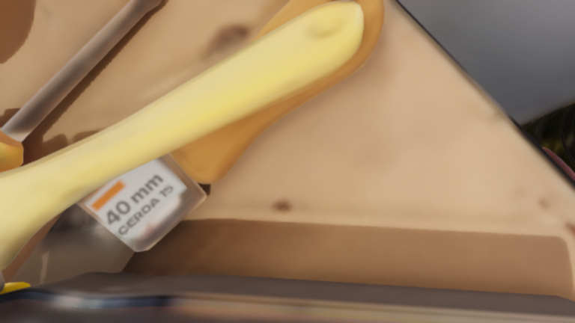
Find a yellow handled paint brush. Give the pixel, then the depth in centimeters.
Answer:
(279, 64), 10.1 centimeters

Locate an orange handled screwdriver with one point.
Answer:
(43, 102)

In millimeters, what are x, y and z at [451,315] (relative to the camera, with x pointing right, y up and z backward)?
(42, -40, -83)

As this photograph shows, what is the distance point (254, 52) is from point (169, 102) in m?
0.03

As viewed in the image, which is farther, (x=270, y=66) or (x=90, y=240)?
(x=90, y=240)

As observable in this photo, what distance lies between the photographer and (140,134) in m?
0.09

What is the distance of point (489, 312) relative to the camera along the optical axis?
86mm

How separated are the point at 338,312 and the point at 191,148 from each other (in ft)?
0.24

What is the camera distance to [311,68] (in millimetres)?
101

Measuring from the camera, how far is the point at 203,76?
3.90 inches

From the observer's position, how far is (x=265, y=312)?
8.4 cm

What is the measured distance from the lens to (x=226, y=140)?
11.8cm

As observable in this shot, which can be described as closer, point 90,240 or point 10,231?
point 10,231

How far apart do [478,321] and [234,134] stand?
0.09m

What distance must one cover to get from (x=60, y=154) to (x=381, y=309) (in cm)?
9.8

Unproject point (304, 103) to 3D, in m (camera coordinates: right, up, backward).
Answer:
(0.007, 0.023, -0.129)

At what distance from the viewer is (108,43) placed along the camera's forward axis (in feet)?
0.43

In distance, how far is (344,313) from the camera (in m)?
0.08
